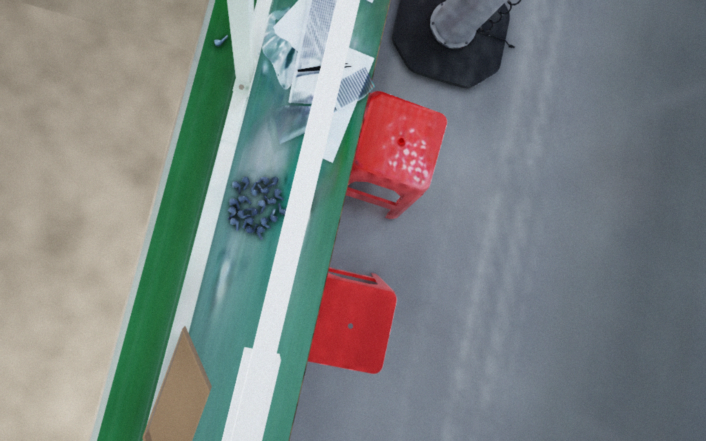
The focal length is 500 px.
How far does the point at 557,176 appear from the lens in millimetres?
2293

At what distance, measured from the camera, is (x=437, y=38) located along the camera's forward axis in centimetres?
216.5

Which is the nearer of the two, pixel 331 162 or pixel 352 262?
pixel 331 162

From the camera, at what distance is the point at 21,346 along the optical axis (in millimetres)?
635

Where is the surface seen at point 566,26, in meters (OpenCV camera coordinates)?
(1.012, -0.920, 2.350)

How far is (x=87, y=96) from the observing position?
668 mm

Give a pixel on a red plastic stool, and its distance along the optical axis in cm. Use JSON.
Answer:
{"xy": [385, 150], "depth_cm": 159.8}

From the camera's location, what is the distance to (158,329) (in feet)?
3.930

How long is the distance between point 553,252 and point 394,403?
985mm

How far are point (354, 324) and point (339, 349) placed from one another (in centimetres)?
9.0

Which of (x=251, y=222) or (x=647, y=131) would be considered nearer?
(x=251, y=222)

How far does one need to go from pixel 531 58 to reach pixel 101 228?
7.075 feet

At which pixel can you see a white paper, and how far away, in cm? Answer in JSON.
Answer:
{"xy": [294, 30], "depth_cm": 129.7}

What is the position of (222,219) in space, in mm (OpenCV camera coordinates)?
(-326, -3, 1235)

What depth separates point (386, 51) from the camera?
2.169 metres

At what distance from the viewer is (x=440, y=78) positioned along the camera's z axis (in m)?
2.168

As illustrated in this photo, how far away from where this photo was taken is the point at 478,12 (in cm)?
189.3

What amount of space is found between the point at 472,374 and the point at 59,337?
6.021 ft

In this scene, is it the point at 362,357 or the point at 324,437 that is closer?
the point at 362,357
